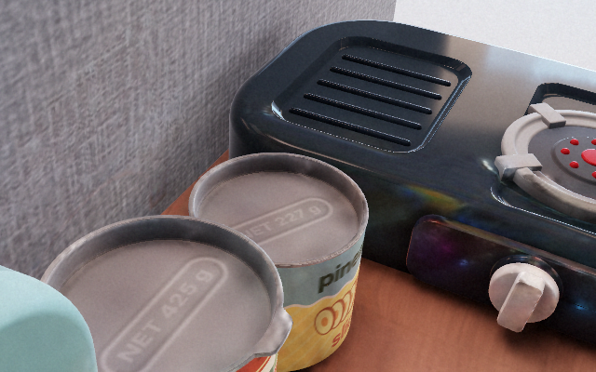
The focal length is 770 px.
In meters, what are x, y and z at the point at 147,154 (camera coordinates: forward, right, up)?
(0.347, -0.068, 0.014)

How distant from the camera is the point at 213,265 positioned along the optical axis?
0.741 ft

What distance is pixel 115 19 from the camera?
292mm

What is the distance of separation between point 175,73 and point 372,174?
10.1 cm

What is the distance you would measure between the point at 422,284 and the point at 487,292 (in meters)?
0.029

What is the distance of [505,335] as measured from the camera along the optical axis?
12.34 inches

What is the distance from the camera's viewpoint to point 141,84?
32.4 centimetres

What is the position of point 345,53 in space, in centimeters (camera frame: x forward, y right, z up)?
(41.4, 2.6, 7.2)

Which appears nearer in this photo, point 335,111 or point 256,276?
point 256,276

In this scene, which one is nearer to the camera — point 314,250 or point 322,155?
point 314,250

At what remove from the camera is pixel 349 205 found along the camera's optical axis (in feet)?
0.963

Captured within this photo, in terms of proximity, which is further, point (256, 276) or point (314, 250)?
point (314, 250)

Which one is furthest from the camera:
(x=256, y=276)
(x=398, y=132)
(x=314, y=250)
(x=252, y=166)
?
(x=398, y=132)

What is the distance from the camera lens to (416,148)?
34.4 centimetres

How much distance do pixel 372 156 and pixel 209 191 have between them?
7.7 cm

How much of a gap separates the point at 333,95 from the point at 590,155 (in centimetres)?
12.2

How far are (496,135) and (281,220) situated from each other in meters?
0.124

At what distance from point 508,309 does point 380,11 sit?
0.372 meters

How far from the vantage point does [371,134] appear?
0.350m

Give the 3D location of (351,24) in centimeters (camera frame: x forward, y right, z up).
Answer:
(43.4, 3.0, 9.1)

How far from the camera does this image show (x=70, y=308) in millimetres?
126

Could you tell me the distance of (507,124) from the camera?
0.360 meters

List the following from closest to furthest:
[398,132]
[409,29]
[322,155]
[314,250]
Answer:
1. [314,250]
2. [322,155]
3. [398,132]
4. [409,29]
